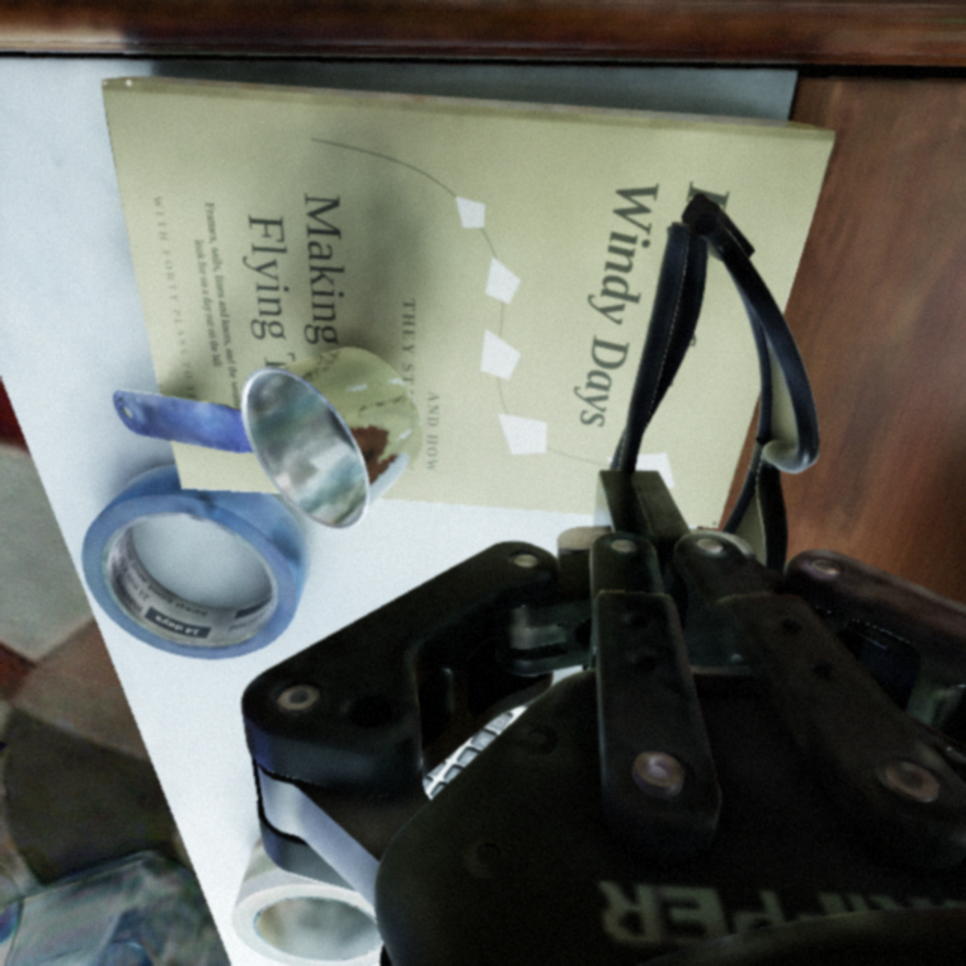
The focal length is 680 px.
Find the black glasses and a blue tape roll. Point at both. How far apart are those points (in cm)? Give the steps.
Black glasses: pixel (679, 283), depth ≈ 13.9 cm
Blue tape roll: pixel (107, 548), depth ≈ 29.3 cm
Gap in the image plane ≈ 21.2 cm
Depth gap = 29.3 − 13.9 = 15.4 cm
Distance = √(gap in the image plane² + depth gap²) = √(21.2² + 15.4²) = 26.2 cm
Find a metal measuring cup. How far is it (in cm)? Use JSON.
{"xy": [328, 417], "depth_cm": 24.5}
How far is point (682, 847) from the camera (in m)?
0.067
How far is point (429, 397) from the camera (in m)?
0.242
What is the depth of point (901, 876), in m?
0.068
